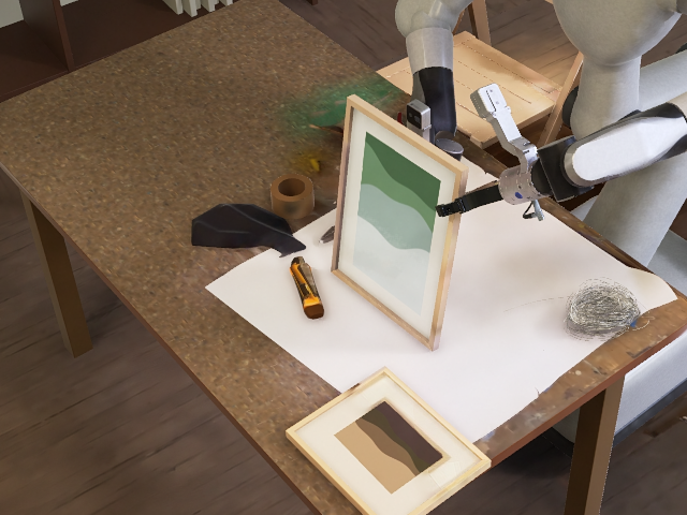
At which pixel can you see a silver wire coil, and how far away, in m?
(578,305), 2.203 m

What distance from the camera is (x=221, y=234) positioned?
239.5 centimetres

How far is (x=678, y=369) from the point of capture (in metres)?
2.844

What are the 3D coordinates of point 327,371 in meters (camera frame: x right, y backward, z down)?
(-0.027, -2.155, 0.199)

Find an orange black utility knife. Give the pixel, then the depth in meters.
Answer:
[306,285], 2.277 meters

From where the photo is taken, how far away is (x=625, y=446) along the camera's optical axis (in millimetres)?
2913

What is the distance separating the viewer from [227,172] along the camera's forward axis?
2552 mm

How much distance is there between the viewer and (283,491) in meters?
2.855

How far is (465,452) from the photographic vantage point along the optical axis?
200.2 cm

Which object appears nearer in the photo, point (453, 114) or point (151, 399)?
point (453, 114)

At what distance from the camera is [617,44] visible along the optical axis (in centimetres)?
222.9

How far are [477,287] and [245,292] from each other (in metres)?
0.431

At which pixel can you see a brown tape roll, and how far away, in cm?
[294, 188], 247.4 cm

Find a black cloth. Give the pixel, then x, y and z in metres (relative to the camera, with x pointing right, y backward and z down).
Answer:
(221, 229), at (-0.238, -2.417, -0.056)

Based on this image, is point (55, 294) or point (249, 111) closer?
point (249, 111)

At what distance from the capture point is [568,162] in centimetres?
172.1

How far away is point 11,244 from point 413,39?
5.093 feet

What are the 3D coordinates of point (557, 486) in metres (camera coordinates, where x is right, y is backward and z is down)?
(0.493, -2.840, 0.528)

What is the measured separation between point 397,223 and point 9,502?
1294 millimetres

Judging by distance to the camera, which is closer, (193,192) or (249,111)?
(193,192)

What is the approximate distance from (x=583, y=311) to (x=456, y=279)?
25.0 centimetres
